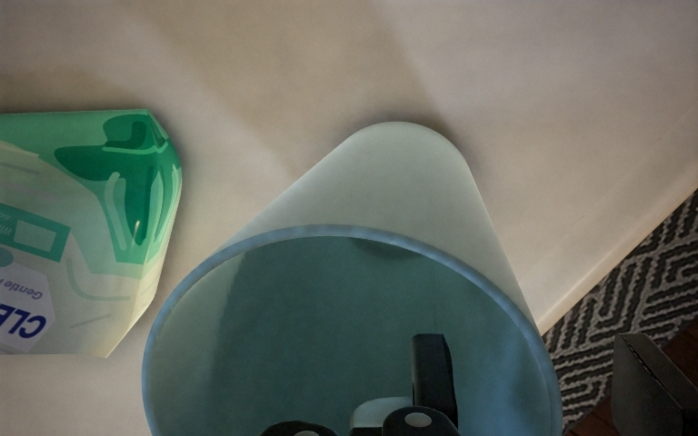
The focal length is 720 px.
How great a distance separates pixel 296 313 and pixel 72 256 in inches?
3.65

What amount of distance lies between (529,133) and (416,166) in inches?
3.11

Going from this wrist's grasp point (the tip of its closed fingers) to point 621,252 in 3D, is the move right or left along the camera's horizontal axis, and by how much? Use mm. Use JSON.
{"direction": "right", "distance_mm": 59}

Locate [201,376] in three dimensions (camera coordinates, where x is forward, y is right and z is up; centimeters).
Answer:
(17.5, -3.6, -3.9)

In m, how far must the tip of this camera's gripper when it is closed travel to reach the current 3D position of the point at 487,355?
0.031

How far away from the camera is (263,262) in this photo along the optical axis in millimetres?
208

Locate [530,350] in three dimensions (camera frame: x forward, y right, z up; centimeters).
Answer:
(15.6, 3.9, -2.9)

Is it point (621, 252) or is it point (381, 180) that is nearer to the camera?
point (381, 180)

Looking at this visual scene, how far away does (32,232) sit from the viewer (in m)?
0.258

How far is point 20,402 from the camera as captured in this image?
1.094 ft

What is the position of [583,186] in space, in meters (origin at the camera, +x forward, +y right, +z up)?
(0.255, 0.083, 0.011)

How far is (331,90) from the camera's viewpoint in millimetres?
255

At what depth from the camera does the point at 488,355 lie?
19.4 cm

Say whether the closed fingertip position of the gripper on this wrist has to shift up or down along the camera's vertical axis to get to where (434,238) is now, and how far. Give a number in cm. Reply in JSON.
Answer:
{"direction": "up", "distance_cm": 3.2}

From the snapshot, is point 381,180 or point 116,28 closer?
point 381,180

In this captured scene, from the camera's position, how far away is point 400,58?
247mm

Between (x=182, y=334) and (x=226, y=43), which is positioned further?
(x=226, y=43)

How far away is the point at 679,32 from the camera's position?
0.230 meters

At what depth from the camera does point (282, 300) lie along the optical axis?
0.219m

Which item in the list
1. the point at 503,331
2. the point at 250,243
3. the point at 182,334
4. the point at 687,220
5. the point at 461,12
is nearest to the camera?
the point at 250,243

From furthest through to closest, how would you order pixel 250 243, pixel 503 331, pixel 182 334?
pixel 503 331 > pixel 182 334 > pixel 250 243

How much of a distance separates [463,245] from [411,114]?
120 millimetres

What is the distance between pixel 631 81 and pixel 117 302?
198mm

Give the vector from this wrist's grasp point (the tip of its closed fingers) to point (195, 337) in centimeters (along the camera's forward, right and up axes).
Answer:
(0.7, -7.7, 0.7)

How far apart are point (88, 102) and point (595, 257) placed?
197 mm

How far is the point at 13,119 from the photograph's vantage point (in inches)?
10.74
